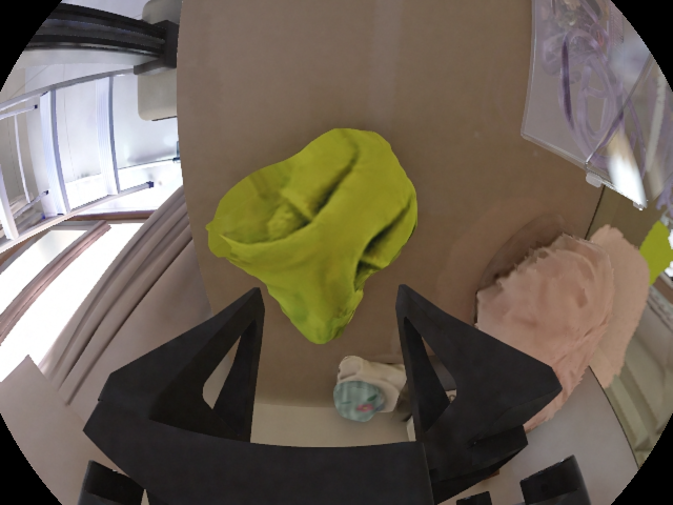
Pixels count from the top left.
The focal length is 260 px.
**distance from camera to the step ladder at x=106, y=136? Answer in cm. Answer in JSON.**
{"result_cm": 60.5}

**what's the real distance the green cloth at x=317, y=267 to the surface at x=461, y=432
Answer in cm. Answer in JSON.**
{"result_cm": 12.3}

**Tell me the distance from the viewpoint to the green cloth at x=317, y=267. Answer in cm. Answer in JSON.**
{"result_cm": 15.8}

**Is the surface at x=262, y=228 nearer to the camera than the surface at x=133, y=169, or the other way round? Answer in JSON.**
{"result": "surface at x=262, y=228"}

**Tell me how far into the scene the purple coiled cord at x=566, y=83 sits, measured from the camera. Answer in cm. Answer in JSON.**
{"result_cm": 8.4}

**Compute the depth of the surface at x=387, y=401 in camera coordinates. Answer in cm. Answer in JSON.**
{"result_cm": 28.5}

